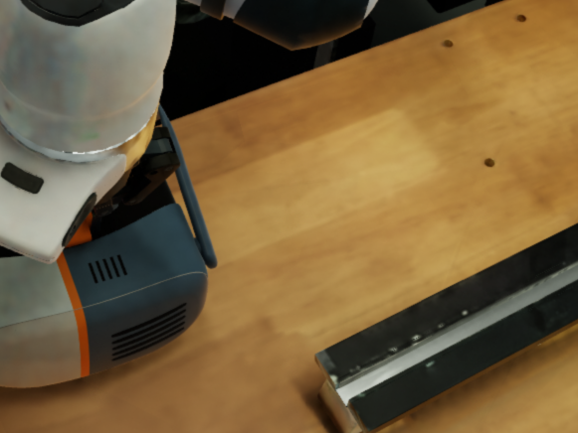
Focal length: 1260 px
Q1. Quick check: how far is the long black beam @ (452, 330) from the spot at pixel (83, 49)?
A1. about 46.8 centimeters

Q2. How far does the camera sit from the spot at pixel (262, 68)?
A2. about 165.0 centimeters

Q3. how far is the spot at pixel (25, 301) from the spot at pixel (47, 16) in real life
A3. about 33.6 centimeters

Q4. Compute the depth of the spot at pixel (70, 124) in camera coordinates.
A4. about 60.2 centimeters

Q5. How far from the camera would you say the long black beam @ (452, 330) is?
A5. about 92.3 centimeters

